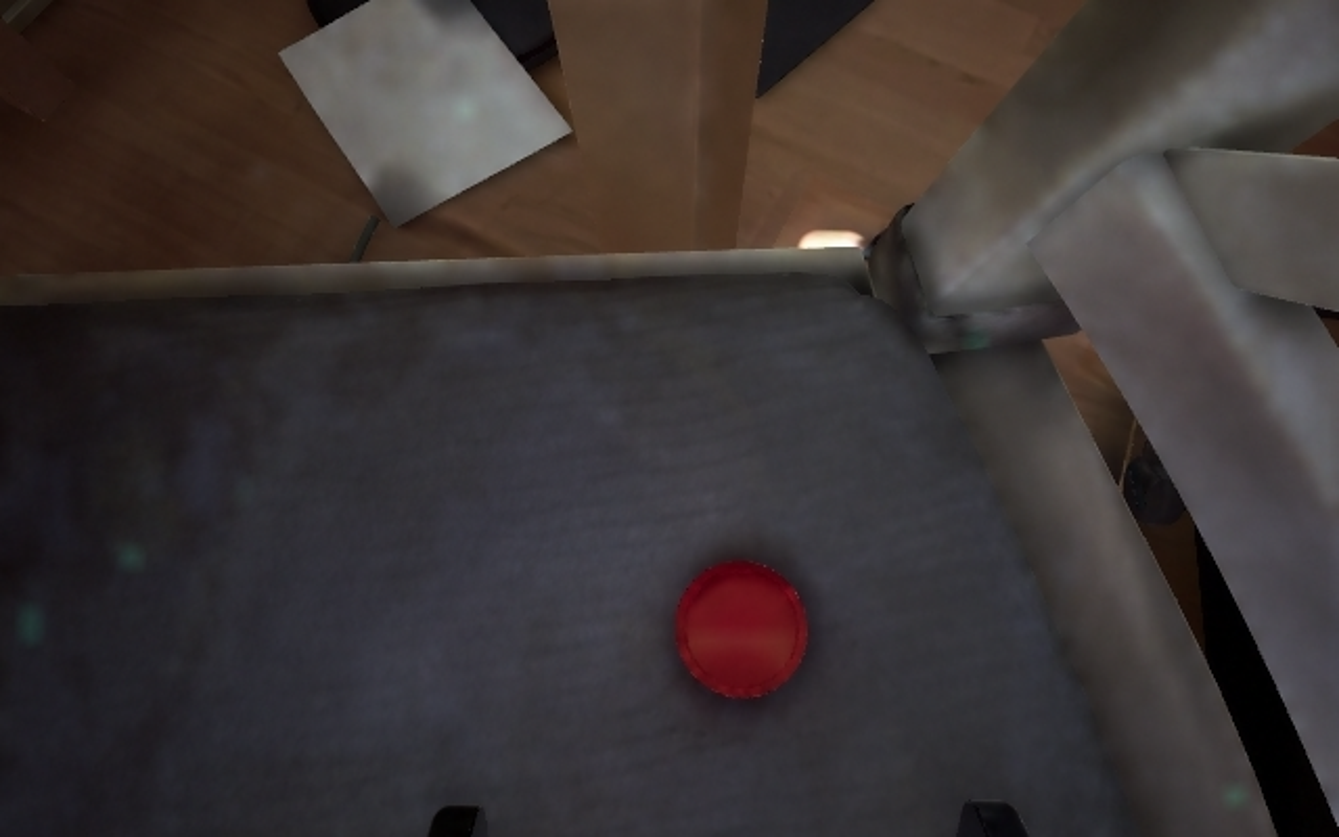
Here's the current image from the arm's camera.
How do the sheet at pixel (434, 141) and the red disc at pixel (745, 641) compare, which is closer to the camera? the red disc
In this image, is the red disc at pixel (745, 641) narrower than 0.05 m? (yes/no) yes
